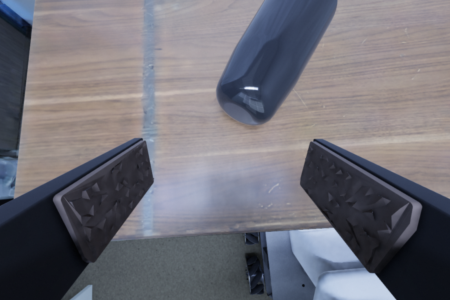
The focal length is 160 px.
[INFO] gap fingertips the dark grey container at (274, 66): 14.1 centimeters
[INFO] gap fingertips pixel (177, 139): 18.6 centimeters
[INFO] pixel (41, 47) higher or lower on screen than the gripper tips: higher
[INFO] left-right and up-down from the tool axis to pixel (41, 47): 32.7 centimeters to the left, 10.1 centimeters up
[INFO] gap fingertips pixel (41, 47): 42.3 centimeters
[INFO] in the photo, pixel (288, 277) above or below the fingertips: below
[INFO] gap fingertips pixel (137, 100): 24.7 centimeters
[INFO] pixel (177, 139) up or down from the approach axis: down
